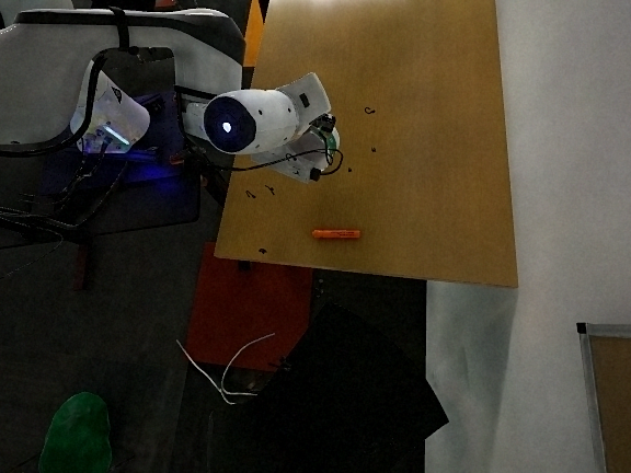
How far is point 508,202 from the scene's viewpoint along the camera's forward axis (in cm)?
75.9

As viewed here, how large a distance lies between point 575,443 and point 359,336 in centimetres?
52.9

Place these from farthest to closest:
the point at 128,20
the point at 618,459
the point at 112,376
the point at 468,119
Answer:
the point at 112,376 → the point at 468,119 → the point at 618,459 → the point at 128,20

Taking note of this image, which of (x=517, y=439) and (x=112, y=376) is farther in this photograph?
(x=112, y=376)

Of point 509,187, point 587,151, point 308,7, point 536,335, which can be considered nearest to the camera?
point 587,151

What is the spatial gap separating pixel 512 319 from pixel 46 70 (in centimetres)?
93.9

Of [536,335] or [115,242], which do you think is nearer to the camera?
[536,335]

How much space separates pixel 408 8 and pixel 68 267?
207.8 centimetres

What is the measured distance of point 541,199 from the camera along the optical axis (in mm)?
648

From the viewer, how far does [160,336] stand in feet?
4.70

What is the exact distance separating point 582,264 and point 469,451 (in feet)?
2.17

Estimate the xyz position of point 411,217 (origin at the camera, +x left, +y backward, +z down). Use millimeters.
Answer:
(-244, -765, -50)

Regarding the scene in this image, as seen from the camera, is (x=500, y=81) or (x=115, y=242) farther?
(x=115, y=242)

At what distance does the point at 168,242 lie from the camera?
5.178ft

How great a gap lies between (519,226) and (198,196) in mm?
820

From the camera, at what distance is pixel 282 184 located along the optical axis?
81.9cm

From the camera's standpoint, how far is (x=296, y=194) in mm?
807

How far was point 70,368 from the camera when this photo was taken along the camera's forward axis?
55.78 inches

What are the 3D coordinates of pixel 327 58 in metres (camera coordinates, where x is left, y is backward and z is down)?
(-0.031, -0.944, -0.583)

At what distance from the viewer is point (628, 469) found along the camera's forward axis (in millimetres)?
409

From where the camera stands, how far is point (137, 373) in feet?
4.56

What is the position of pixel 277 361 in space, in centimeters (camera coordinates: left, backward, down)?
(19.1, -136.4, 60.2)

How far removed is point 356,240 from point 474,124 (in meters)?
0.47
